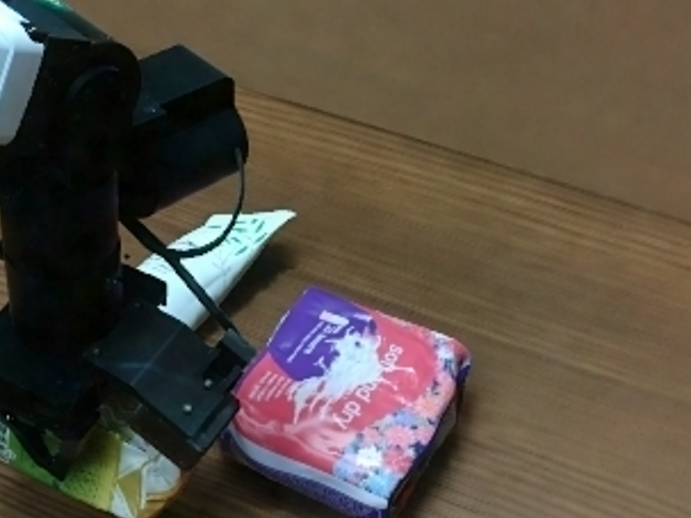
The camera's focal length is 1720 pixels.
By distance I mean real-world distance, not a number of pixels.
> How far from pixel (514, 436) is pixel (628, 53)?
Straight line: 0.279 m.
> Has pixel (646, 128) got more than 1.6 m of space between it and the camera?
no
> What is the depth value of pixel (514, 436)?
It's about 1.051 m away.
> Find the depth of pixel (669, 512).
1.011 m, roughly.
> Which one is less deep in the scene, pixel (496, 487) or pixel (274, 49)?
Pixel (496, 487) is nearer the lens.
